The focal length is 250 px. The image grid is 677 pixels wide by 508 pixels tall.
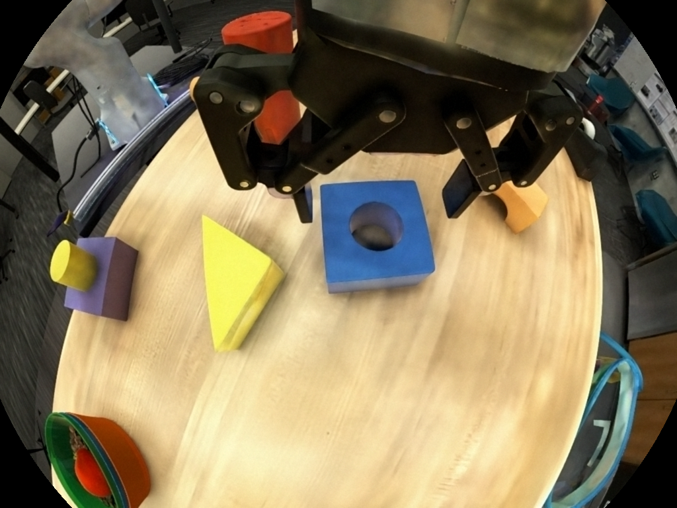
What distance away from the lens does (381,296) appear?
196 millimetres

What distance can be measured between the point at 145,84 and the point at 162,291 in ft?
1.623

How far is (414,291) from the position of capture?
197 millimetres

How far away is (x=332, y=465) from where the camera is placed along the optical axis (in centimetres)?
14.9

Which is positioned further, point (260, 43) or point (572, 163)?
point (572, 163)

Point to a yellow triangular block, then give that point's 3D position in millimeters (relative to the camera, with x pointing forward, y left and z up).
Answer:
(248,287), at (157, 58, -22)

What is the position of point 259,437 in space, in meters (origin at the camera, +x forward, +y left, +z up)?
(0.156, 0.062, -0.144)

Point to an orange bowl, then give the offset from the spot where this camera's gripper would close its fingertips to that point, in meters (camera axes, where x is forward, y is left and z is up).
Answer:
(119,437), offset (-0.043, 0.228, -0.194)

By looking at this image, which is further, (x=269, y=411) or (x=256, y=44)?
(x=269, y=411)

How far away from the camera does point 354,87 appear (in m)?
0.063

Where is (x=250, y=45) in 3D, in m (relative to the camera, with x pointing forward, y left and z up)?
(0.088, 0.042, 0.100)

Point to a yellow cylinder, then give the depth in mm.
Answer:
(80, 262), 139 mm

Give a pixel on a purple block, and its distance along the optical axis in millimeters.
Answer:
(112, 261), 167 millimeters

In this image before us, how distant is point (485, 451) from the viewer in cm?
14.8

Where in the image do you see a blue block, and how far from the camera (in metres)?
(384,207), 0.185 metres

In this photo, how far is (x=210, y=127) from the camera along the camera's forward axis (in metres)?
0.068

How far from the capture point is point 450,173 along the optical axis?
238 mm

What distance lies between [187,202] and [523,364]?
1.189 ft

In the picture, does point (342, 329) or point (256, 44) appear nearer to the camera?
point (256, 44)

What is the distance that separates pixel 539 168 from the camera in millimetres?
90

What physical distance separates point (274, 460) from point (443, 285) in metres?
0.201
